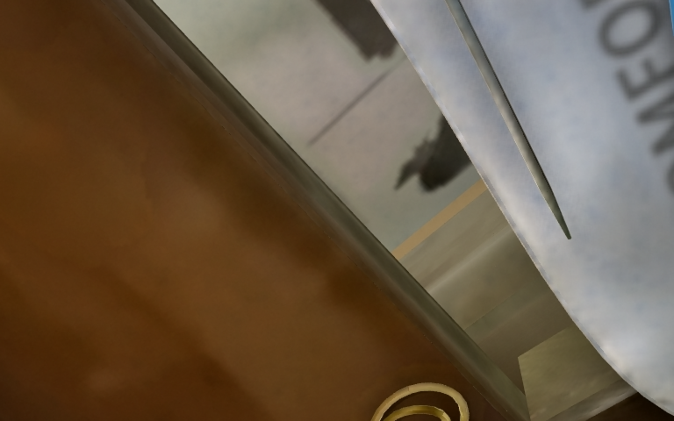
From the lens, the twisted rubber band at (391, 398) is about 5.6 inches away.
Point (524, 224) and the wooden handled awl at (457, 17) differ in depth, and the closer of them is the wooden handled awl at (457, 17).
By my estimate, point (598, 204) is 4.6 inches from the camera.
The camera sees point (663, 96) at a depth of 4.3 inches.
Straight-line distance, the wooden handled awl at (457, 17) to point (595, 197): 1.5 inches.
Looking through the camera, point (515, 64) is about 4.4 inches away.
Point (663, 284) has a depth from the camera of 4.8 inches.
